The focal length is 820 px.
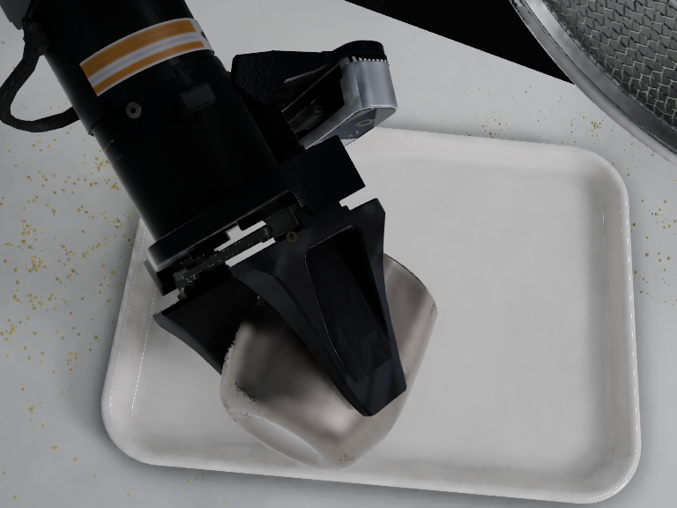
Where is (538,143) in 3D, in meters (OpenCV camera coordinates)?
(0.112, -0.062, 0.454)

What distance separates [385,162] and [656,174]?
0.513 feet

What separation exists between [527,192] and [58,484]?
28.5 cm

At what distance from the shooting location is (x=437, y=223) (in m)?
0.445

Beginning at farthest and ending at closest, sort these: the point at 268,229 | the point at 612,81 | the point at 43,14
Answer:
the point at 43,14 → the point at 268,229 → the point at 612,81

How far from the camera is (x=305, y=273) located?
0.271 m

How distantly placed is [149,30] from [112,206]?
6.84 inches

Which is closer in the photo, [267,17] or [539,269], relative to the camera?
[539,269]

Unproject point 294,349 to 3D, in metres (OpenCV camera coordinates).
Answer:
(-0.016, 0.035, 0.297)

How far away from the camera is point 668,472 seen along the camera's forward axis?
397 millimetres

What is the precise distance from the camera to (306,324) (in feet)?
0.908

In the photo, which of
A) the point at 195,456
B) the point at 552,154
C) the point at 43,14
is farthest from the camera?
the point at 552,154

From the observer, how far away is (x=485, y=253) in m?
0.438

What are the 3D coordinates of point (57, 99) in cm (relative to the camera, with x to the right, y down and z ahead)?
(-16.1, -8.9, 47.5)

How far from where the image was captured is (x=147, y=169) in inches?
11.76

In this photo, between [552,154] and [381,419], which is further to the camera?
[552,154]

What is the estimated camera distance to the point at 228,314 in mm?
360

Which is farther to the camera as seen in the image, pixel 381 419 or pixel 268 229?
pixel 381 419

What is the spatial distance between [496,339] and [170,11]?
228 mm

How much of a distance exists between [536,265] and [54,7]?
269 mm

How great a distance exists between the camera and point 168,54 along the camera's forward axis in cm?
29.5

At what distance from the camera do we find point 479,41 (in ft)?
3.102

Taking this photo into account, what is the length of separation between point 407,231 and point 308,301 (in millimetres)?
178
